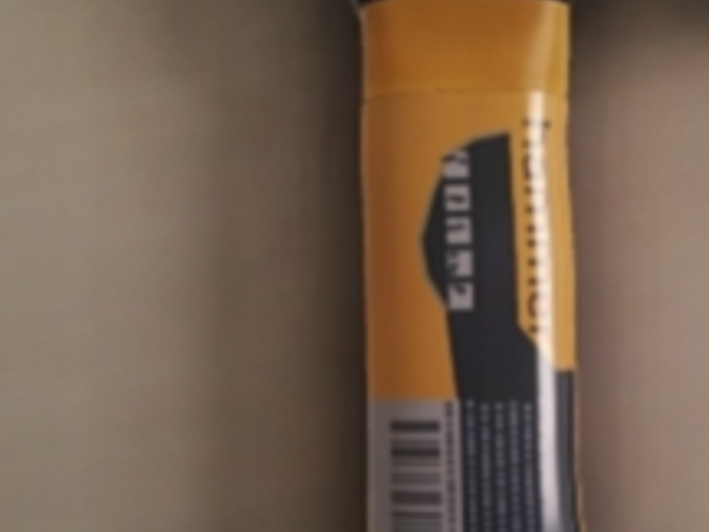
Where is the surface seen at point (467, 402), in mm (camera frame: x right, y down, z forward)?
(13, 15, 104)

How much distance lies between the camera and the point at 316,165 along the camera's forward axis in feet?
0.42

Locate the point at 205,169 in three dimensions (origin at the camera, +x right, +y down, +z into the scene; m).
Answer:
(-0.019, -0.013, 0.129)

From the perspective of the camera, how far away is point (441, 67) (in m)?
0.10

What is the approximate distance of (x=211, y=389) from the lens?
127 millimetres

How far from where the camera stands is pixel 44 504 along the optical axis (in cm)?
12.8

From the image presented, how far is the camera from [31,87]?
13.1 centimetres

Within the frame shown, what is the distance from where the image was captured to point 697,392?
12.1 cm

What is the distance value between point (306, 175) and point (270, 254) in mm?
11

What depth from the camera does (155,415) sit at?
128mm

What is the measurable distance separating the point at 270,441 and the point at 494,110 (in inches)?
2.06

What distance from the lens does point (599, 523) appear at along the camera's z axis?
12.2 centimetres

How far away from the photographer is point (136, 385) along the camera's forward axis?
128 millimetres

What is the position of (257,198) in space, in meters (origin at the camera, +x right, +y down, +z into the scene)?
(-0.012, -0.009, 0.128)
